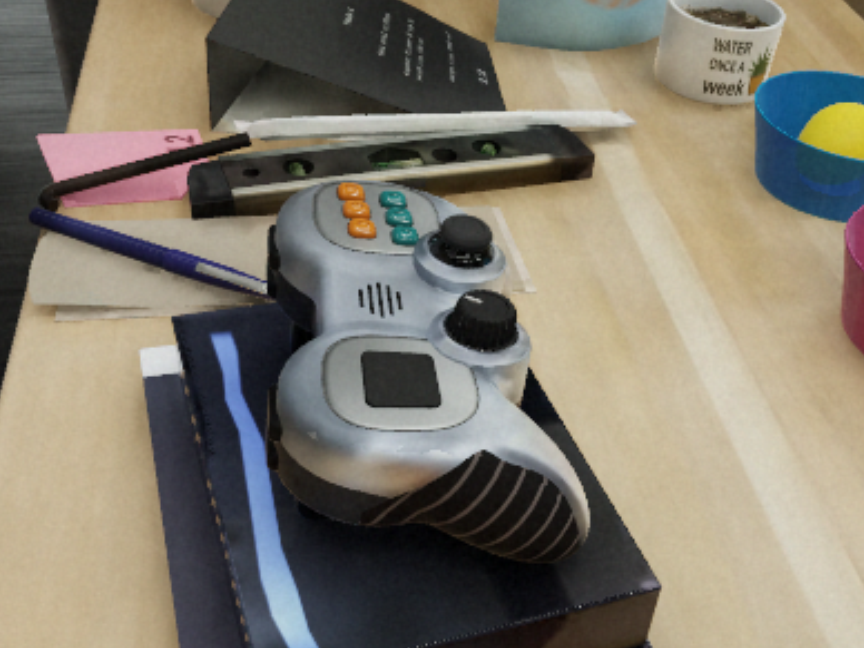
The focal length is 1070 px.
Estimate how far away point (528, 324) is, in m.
0.525
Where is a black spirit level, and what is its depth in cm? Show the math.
Pixel: (246, 194)
Endpoints: (189, 191), (589, 147)
Size in pixels = √((589 - 189)² + (191 - 147)²) = 402 px
Real size ≈ 22.6 cm
Depth = focal length × real size / size in pixels = 1070 × 22.6 / 402 = 60.2 cm
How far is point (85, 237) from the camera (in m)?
0.521
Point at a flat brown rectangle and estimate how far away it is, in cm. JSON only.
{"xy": [83, 288], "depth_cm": 49.3}
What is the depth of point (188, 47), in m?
0.706
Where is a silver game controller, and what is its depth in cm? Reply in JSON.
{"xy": [433, 310], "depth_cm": 34.2}
